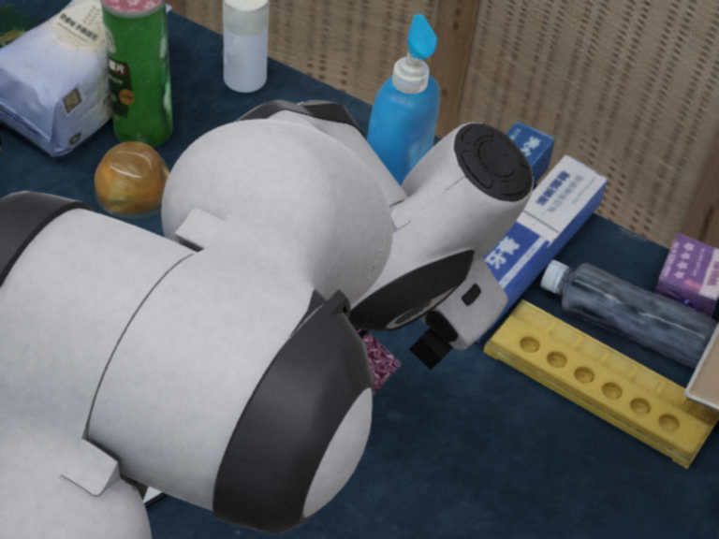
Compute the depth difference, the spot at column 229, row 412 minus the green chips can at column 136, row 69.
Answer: -0.91 metres
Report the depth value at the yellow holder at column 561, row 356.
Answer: 1.45 metres
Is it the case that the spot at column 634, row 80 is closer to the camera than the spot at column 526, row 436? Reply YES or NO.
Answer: NO
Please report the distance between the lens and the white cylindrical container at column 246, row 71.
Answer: 1.66 metres
